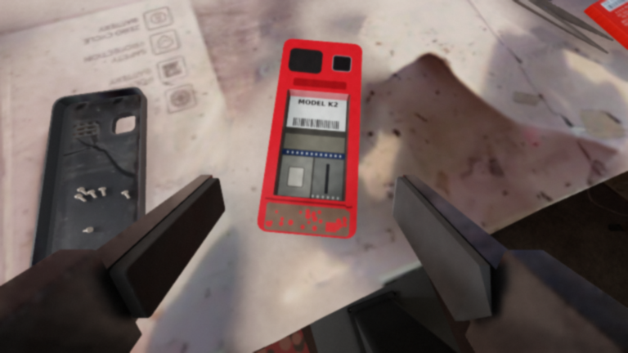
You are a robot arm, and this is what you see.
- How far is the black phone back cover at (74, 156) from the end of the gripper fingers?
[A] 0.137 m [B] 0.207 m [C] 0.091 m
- A
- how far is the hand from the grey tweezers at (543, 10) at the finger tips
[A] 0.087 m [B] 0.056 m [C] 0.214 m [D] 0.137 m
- C
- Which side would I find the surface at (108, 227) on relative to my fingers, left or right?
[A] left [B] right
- A
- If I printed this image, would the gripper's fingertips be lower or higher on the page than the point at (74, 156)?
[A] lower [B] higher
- A
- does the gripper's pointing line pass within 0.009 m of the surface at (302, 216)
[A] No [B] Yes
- A
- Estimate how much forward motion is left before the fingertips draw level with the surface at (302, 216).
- 0.013 m
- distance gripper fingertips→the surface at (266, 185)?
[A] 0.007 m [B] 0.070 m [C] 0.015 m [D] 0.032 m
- D
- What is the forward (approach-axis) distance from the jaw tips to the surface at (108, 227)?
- 0.017 m
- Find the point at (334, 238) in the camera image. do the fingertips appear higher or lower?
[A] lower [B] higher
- B
